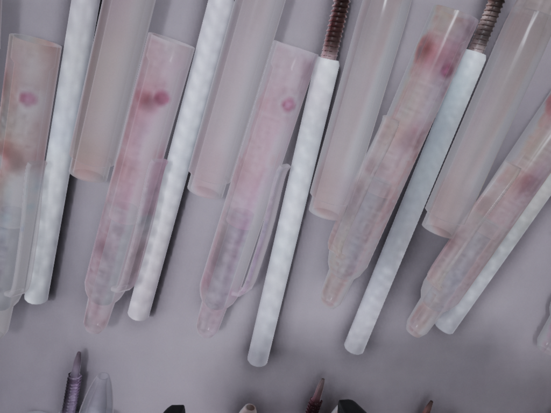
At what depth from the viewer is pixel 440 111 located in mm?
130

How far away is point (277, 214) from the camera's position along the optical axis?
0.465ft

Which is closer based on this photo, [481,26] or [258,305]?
[481,26]

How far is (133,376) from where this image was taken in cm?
15.7

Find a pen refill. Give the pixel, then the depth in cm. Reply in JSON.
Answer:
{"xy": [273, 303], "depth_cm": 14.4}

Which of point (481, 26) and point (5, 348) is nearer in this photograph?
point (481, 26)

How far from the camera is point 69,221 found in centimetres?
14.0

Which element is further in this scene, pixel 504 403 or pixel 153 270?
pixel 504 403

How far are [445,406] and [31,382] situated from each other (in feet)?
0.42

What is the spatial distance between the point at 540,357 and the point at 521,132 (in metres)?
0.07

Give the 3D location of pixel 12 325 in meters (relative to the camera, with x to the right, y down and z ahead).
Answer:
(-0.075, 0.034, 0.149)

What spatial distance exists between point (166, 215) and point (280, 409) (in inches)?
2.92

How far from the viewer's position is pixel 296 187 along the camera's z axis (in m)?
0.13

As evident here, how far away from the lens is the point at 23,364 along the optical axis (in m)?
0.15

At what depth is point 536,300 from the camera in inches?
6.07

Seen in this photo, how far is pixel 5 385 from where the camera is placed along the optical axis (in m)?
0.16

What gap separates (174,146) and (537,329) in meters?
0.12

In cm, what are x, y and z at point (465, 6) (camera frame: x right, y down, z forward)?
(4.6, -4.8, 12.6)

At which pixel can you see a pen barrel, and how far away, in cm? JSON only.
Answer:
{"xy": [225, 149], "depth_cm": 12.4}
